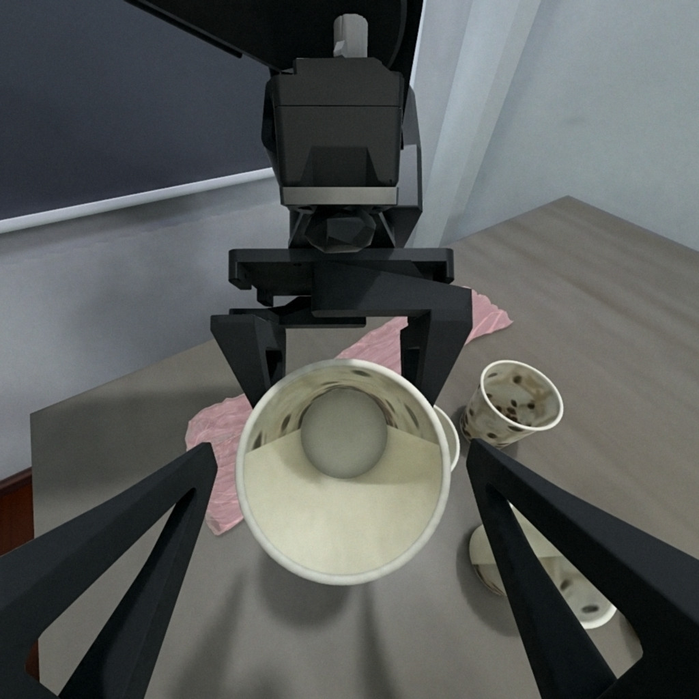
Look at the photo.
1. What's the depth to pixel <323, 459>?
7 inches.
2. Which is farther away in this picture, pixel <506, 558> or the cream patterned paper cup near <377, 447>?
The cream patterned paper cup near <377, 447>.
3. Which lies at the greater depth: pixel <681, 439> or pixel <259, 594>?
Pixel <681, 439>.
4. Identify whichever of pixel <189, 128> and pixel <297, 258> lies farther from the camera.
Pixel <189, 128>.
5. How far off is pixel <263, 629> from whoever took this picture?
9 inches.
